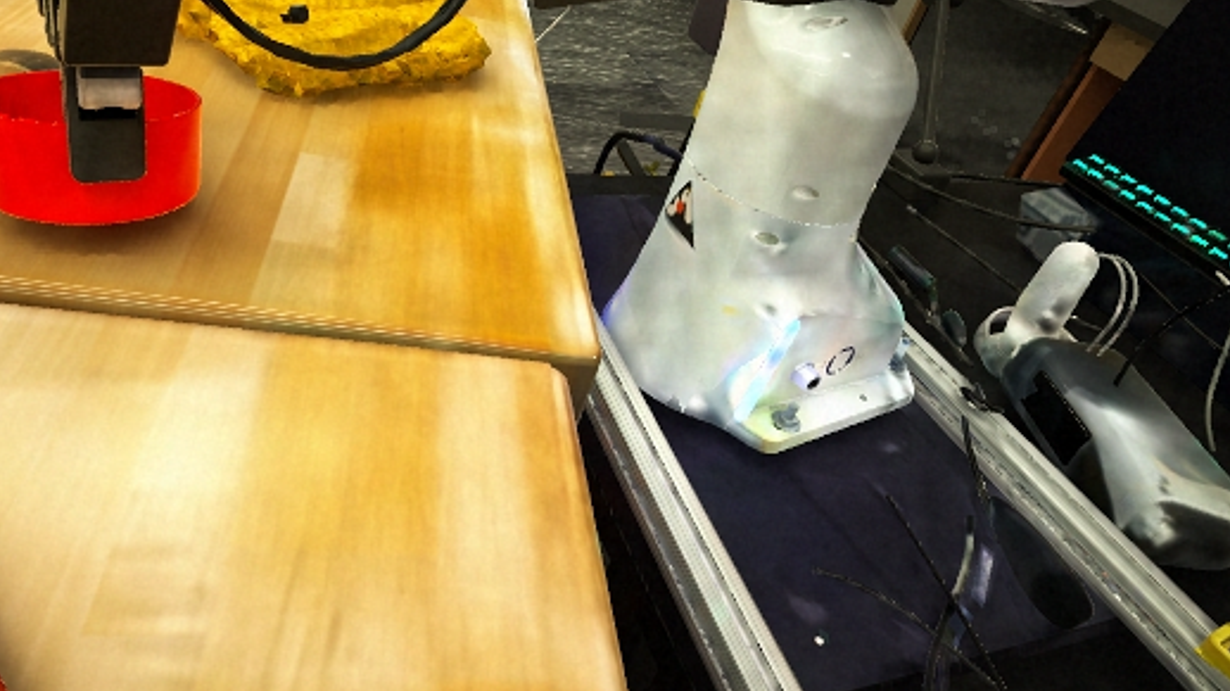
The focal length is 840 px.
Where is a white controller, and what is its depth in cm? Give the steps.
Pixel: (1043, 300)
Edge pixels: (990, 370), (1099, 261)
Size in the image = sqrt((1099 - 990)**2 + (370 - 261)**2) = 154 px
Actual size ~ 12.0 cm
Depth = focal length * actual size / size in the image = 840 * 12.0 / 154 = 65.5 cm
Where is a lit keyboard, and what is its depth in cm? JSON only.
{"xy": [1117, 186], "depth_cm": 82.4}
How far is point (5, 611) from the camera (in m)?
0.185
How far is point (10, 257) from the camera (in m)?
0.279
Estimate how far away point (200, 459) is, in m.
0.230
